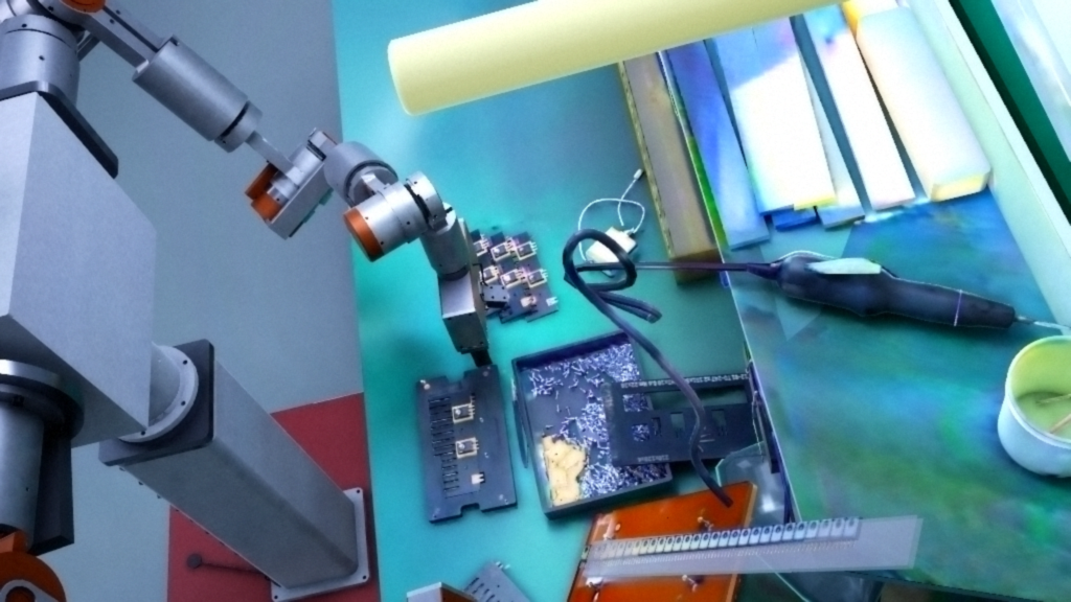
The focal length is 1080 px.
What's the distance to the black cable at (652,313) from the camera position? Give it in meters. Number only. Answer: 1.05
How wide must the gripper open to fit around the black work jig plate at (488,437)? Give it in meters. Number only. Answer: 0.12
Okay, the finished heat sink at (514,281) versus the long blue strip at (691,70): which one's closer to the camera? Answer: long blue strip
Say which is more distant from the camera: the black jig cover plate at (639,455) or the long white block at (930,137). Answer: black jig cover plate
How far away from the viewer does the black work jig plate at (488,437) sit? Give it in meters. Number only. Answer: 1.48
